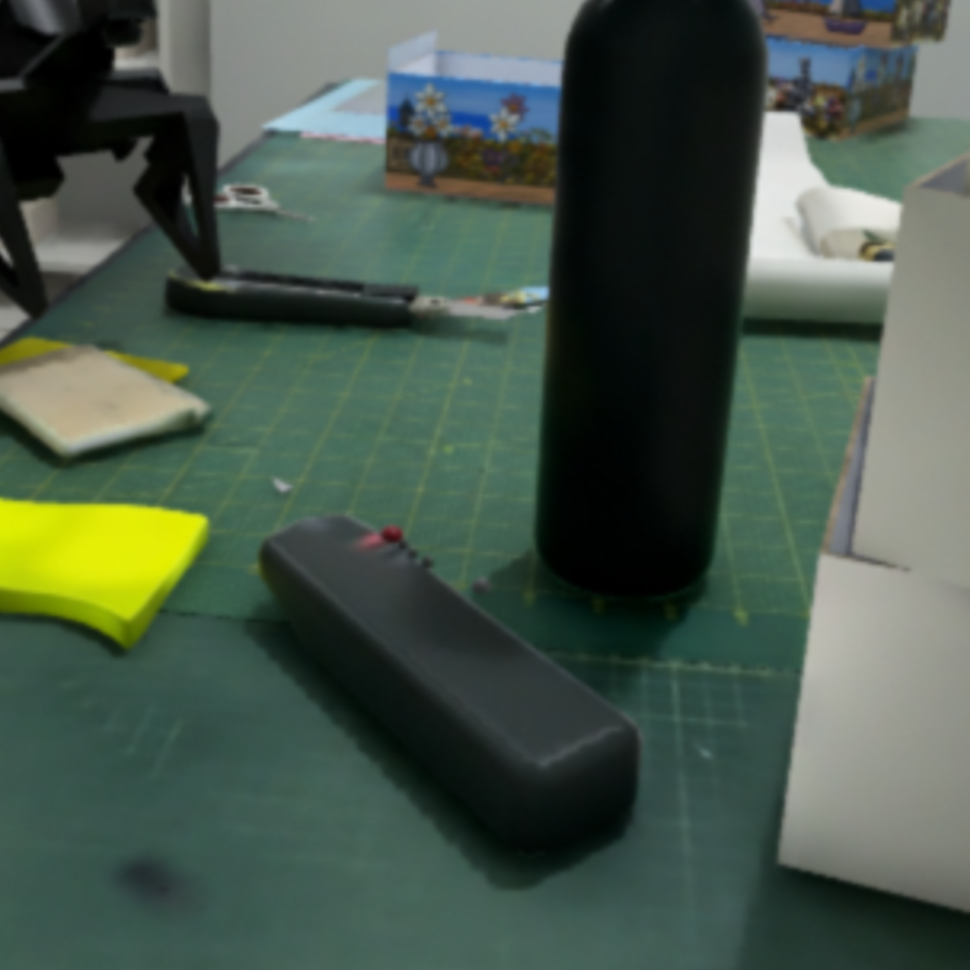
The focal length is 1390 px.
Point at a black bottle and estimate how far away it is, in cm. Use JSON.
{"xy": [617, 212], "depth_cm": 45.5}
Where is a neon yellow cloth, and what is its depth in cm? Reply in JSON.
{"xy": [151, 550], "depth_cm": 50.3}
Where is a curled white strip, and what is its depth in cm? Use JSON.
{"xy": [853, 208], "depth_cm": 98.6}
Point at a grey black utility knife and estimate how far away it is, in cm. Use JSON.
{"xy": [228, 291], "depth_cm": 76.8}
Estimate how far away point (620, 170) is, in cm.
45.0
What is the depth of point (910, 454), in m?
0.331
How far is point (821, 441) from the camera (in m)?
0.656
